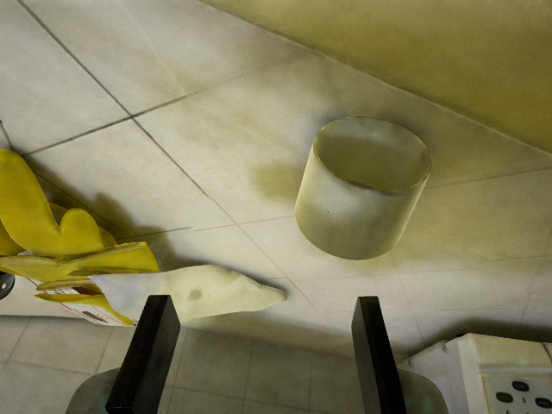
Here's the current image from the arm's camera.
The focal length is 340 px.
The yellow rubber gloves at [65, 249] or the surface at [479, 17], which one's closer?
surface at [479, 17]
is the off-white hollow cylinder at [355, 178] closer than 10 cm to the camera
no
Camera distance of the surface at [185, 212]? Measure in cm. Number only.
26.4
